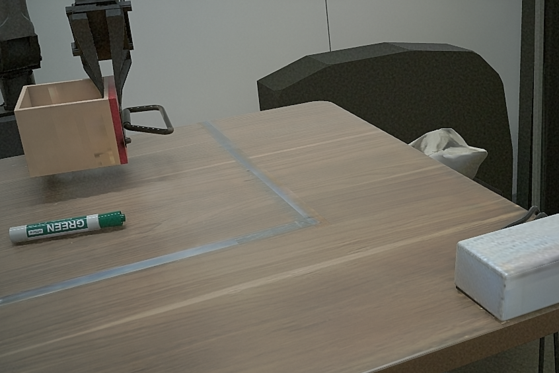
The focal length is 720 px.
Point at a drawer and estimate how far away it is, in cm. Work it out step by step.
Position in the image: (81, 139)
Edge pixels: (19, 133), (165, 111)
Span in pixels = √((165 - 19)² + (133 - 111)²) = 148 px
Real span ≈ 19.6 cm
Distance from the camera = focal length · real span / span in pixels = 720 · 19.6 / 148 = 95.4 cm
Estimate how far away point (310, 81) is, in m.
2.055
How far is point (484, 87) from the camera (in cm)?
232.2
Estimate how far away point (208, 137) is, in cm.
110.8
